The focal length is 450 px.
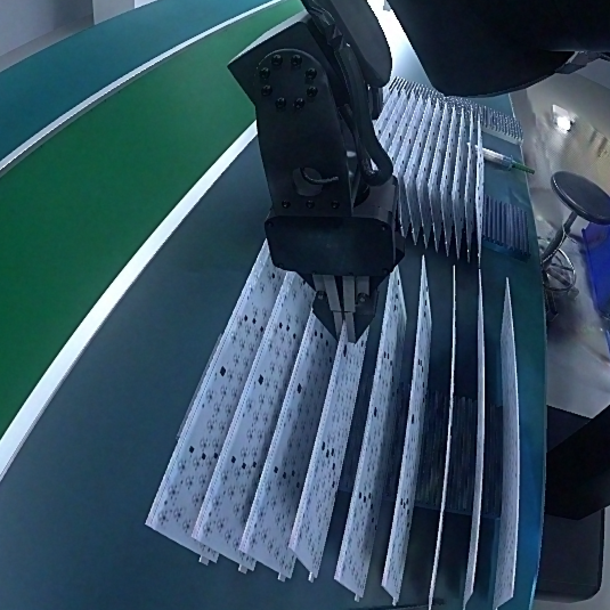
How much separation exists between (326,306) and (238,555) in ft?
0.79

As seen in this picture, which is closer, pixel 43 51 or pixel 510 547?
pixel 510 547

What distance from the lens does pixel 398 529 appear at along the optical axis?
346 mm

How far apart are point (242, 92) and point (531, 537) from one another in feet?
3.72

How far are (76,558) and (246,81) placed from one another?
461 millimetres

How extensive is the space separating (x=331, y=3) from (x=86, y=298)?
568 millimetres

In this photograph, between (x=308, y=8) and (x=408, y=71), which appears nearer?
(x=308, y=8)

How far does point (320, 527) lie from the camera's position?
318 mm

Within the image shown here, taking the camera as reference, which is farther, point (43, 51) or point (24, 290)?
point (43, 51)

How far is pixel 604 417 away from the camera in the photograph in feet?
2.65

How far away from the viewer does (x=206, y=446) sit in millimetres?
384

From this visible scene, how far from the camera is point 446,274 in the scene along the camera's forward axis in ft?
2.32

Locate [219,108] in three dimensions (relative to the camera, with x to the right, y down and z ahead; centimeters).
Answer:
(-20.7, -47.4, 100.0)

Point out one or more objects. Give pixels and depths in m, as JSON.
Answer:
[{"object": "black round stool", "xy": [586, 195], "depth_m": 1.469}, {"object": "thin circuit board", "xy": [305, 528], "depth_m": 0.265}, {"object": "dark ribbed rack", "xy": [512, 228], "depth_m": 0.783}]

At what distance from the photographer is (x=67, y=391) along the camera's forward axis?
0.49 meters

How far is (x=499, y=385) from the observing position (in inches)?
22.85

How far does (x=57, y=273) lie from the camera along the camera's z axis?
620mm

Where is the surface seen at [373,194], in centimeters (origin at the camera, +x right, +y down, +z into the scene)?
(4.1, -6.7, 26.3)
